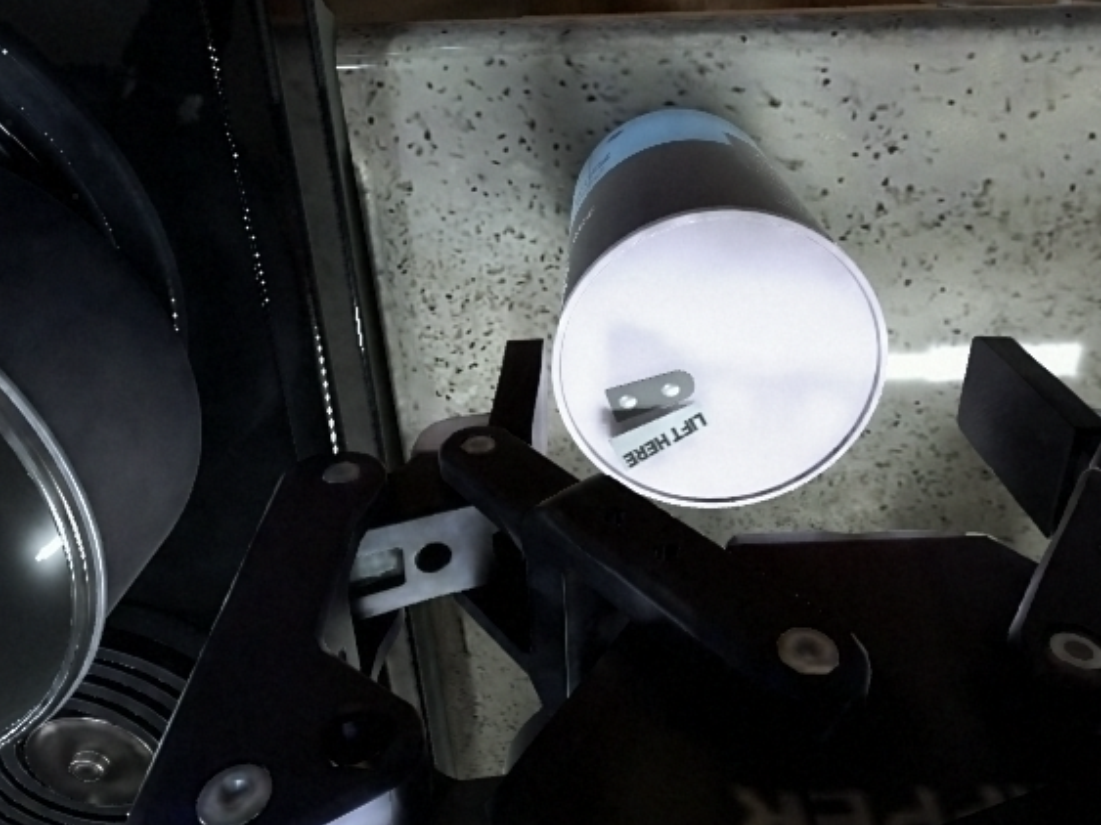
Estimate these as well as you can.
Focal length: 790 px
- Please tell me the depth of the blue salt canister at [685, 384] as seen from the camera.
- Depth: 8.0in.
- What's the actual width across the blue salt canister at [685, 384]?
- 3.3in
